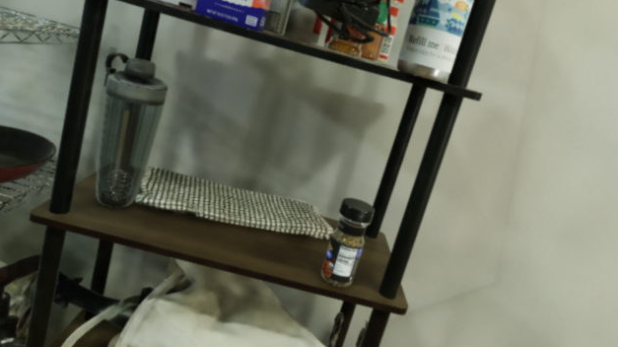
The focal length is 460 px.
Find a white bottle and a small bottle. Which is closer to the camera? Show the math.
White bottle: pixel (448, 0), depth ≈ 60.6 cm
Small bottle: pixel (341, 251), depth ≈ 70.9 cm
Compare the depths: 60.6 < 70.9
Closer to the camera: white bottle
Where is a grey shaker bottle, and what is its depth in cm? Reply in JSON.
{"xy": [139, 132], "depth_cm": 73.9}
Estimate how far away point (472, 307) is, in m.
1.144
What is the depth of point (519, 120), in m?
1.062
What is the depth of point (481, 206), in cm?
109.8
